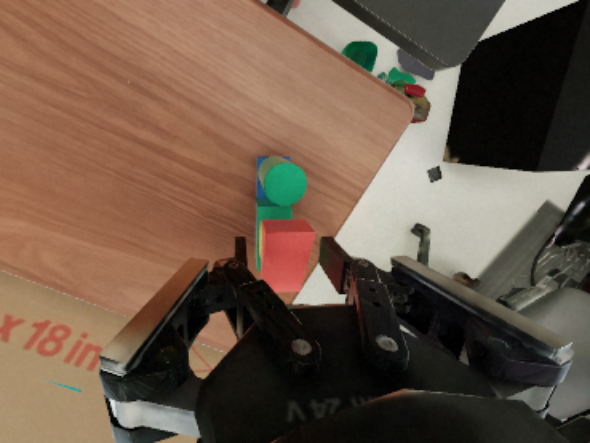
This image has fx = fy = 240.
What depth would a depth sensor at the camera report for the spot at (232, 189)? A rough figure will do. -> The camera is 23 centimetres from the spot at (232, 189).
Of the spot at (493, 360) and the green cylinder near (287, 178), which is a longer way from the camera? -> The green cylinder near (287, 178) is farther.
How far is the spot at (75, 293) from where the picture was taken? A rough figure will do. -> Maybe 22 centimetres.
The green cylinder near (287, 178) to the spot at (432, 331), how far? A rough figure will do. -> Approximately 11 centimetres.
